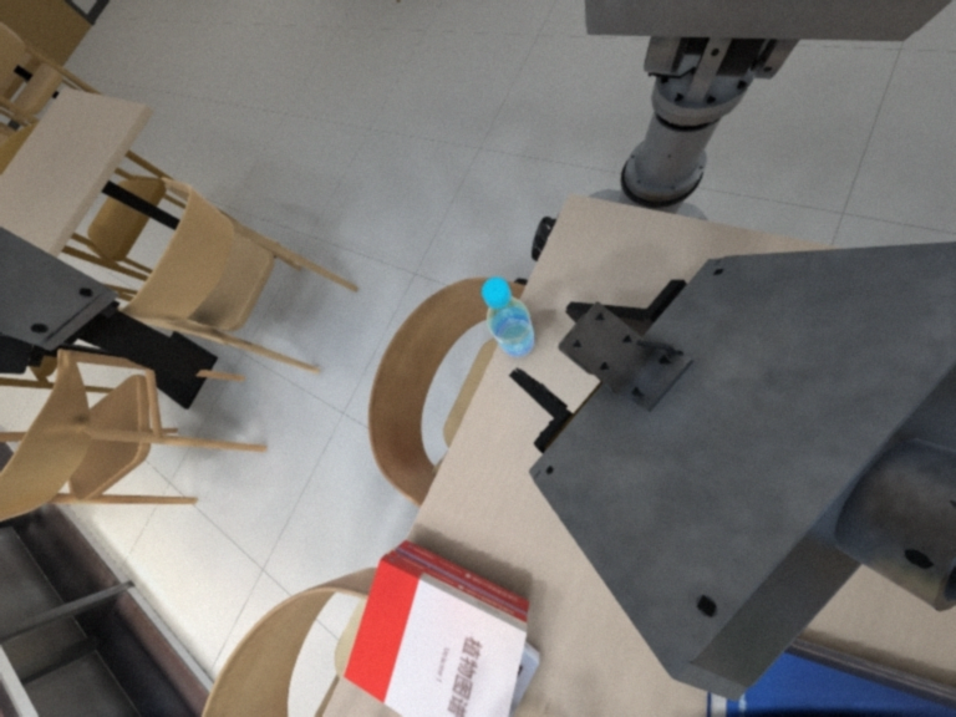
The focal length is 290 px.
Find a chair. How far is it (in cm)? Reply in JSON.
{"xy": [49, 462], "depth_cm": 89.1}
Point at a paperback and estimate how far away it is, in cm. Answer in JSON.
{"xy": [393, 554], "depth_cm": 43.2}
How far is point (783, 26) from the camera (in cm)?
27.6
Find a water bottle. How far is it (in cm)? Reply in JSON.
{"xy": [509, 323], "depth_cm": 35.7}
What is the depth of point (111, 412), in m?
1.189
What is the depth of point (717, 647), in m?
0.074
